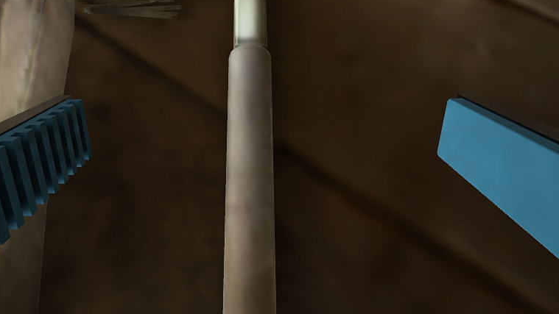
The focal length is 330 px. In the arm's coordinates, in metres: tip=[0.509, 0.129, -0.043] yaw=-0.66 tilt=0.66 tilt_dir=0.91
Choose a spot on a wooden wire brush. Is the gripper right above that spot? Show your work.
Wooden wire brush: pixel (17, 15)
Going straight down, the gripper lands at: (259, 146)
Error right in the picture ~ -0.085 m
Error up in the picture ~ 0.046 m
Picture right, in the arm's axes = (cos(yaw), sin(yaw)) = (cos(-0.66), sin(-0.66)) = (0.790, -0.613)
Picture up, in the arm's axes = (-sin(yaw), cos(yaw)) = (0.613, 0.790)
Move = error right * picture right + error up * picture up = -0.085 * (0.790, -0.613) + 0.046 * (0.613, 0.790) = (-0.039, 0.088) m
Target = tip + move = (0.509, 0.129) + (-0.039, 0.088) = (0.470, 0.217) m
Distance to move = sqrt((-0.039)**2 + 0.088**2) = 0.096 m
Lined up (within 0.02 m)? 0.096 >= 0.02, so no
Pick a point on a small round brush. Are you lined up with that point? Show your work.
Small round brush: pixel (257, 209)
Going straight down, the gripper lands at: (259, 146)
Error right in the picture ~ 0.000 m
Error up in the picture ~ -0.019 m
Picture right, in the arm's axes = (cos(yaw), sin(yaw)) = (cos(-0.66), sin(-0.66)) = (0.790, -0.613)
Picture up, in the arm's axes = (-sin(yaw), cos(yaw)) = (0.613, 0.790)
Move = error right * picture right + error up * picture up = 0.000 * (0.790, -0.613) + (-0.019) * (0.613, 0.790) = (-0.012, -0.015) m
Target = tip + move = (0.509, 0.129) + (-0.012, -0.015) = (0.497, 0.114) m
Distance to move = sqrt((-0.012)**2 + (-0.015)**2) = 0.019 m
Lined up (within 0.02 m)? 0.019 < 0.02, so yes
